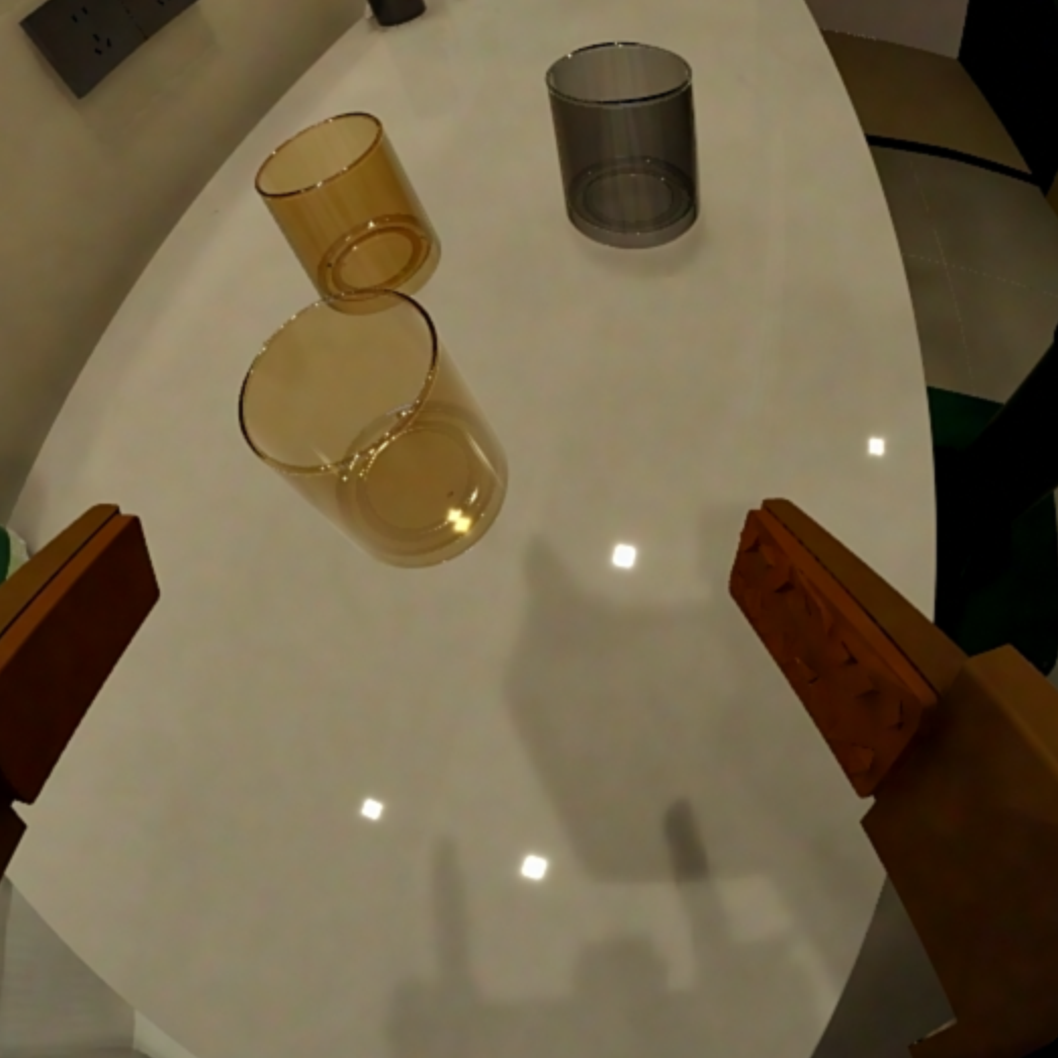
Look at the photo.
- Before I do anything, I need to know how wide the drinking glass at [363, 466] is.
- about 6.6 centimetres
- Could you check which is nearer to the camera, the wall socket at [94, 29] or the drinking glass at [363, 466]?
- the drinking glass
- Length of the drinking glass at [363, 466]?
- about 10.8 centimetres
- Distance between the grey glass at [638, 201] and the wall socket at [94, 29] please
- about 43.3 centimetres
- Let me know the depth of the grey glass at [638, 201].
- about 24.5 centimetres
